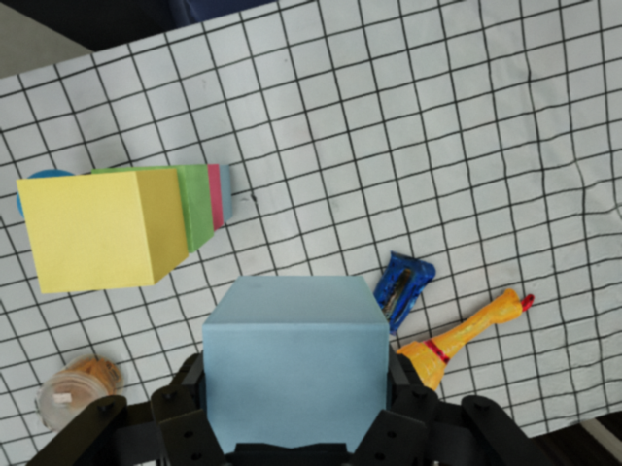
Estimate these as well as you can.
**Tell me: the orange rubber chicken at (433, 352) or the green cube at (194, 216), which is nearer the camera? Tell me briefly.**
The green cube sits closer.

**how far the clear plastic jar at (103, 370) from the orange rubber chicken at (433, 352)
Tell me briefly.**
Approximately 45.4 cm.

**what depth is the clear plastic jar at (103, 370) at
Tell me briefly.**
Somewhere near 50.6 cm.

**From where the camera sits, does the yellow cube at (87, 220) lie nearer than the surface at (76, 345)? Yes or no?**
yes

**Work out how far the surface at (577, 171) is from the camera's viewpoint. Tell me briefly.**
Looks like 49.2 cm.

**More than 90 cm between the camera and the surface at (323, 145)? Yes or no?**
no

